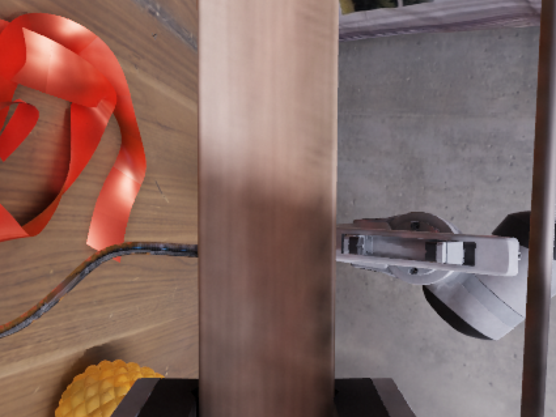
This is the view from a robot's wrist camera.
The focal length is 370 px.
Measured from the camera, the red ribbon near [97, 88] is 0.317 metres away.
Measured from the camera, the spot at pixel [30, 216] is 0.298 metres away.
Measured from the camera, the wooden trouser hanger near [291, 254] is 0.073 metres away.
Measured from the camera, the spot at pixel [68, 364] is 0.347 metres away.
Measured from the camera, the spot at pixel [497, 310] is 0.445 metres away.
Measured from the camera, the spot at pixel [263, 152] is 0.072 metres away.
